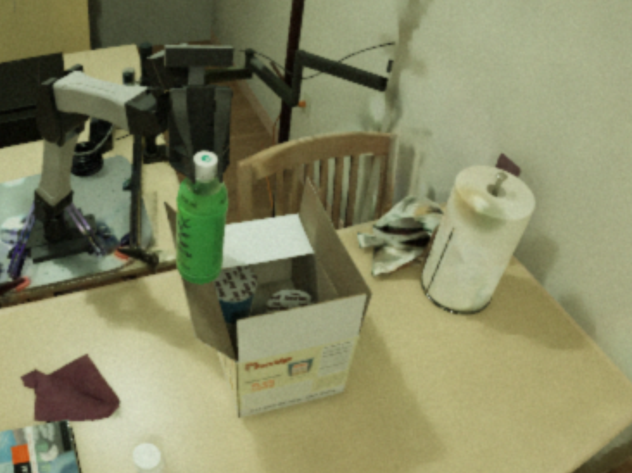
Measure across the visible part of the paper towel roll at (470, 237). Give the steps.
Actual size ~ 15.8 cm
Opposite edges: (439, 226), (512, 252)
Size in the image = sqrt((512 - 439)**2 + (252 - 226)**2) = 77 px
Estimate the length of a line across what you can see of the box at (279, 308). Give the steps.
Actual size ~ 35.4 cm
Opposite edges: (232, 224), (328, 395)
Size in the image = sqrt((328 - 232)**2 + (395 - 224)**2) = 196 px
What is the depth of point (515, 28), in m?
1.237
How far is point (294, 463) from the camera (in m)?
0.785
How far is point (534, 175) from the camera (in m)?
1.275
